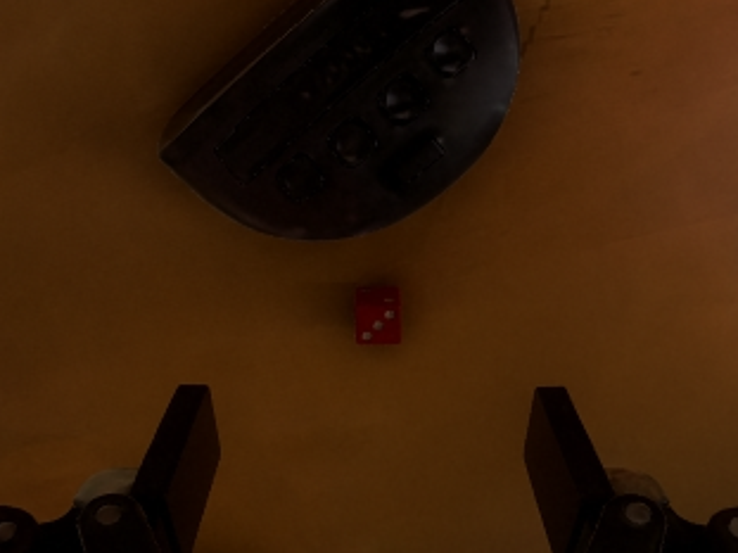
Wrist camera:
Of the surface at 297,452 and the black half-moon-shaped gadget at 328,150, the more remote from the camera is the surface at 297,452.
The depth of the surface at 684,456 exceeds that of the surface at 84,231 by 4 cm.
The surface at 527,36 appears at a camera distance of 16 cm.
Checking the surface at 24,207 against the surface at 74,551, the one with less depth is the surface at 74,551.
